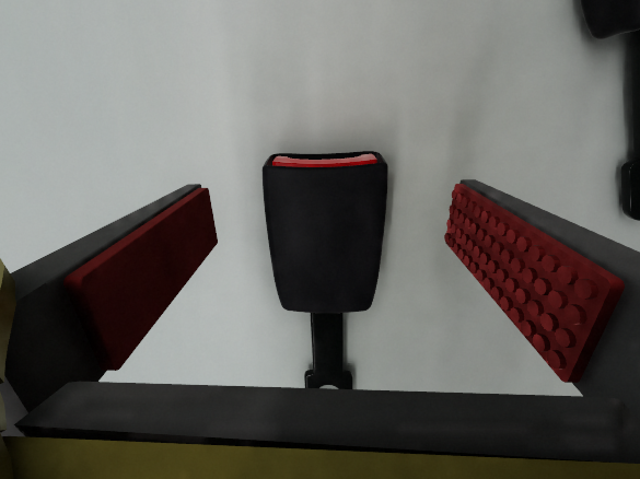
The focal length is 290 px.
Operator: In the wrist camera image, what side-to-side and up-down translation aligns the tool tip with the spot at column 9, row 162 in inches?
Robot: left 6.4 inches and up 0.3 inches
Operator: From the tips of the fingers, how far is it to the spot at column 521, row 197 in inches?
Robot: 3.9 inches
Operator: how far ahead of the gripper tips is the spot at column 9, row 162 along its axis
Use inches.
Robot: 1.3 inches
